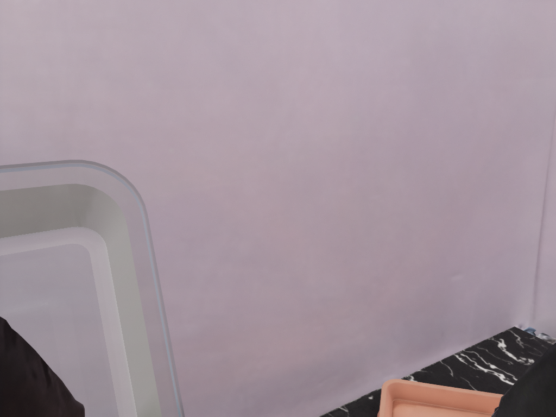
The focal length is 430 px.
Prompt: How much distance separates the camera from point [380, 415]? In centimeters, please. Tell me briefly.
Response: The distance from the camera to point [380, 415] is 42.0 centimeters.

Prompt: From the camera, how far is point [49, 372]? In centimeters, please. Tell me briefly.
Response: From where the picture was taken, point [49, 372] is about 7.9 centimeters away.

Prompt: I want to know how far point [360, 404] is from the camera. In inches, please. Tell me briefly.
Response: Relative to the camera, point [360, 404] sits at a depth of 19.2 inches.

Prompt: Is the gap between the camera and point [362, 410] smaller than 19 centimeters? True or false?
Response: False.

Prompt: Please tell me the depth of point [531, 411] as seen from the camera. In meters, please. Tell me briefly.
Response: The range from the camera to point [531, 411] is 0.075 meters.

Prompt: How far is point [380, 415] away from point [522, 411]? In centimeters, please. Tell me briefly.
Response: The Euclidean distance from point [380, 415] to point [522, 411] measures 38.6 centimeters.

